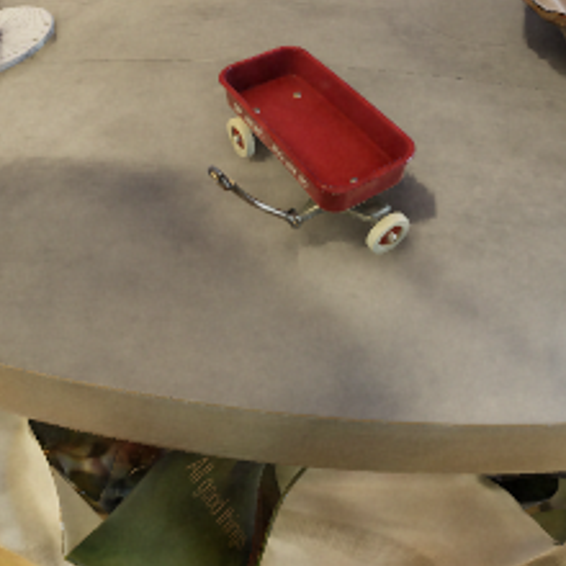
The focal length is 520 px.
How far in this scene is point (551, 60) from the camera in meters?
0.331

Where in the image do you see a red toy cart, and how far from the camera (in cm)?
(310, 106), 24.9 cm

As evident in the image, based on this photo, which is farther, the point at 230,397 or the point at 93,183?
the point at 93,183

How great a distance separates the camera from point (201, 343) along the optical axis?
20.5cm

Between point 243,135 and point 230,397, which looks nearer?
point 230,397

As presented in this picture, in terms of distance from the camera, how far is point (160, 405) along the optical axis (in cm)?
20.2

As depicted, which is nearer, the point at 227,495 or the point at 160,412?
the point at 160,412

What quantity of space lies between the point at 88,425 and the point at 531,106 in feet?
1.047

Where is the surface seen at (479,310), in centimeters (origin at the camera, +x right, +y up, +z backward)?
(8.5, -1.3, -21.7)

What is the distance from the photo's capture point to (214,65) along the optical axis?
31.1 cm

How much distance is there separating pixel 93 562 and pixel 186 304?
36.8cm

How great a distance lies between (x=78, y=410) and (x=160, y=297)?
0.233 feet

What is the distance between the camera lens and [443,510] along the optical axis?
53.3 cm

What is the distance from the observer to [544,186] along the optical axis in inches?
10.18

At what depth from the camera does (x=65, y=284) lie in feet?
0.714

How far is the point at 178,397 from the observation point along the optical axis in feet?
0.631

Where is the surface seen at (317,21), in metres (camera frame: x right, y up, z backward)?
(0.030, 0.186, -0.346)

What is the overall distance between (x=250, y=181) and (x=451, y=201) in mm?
101
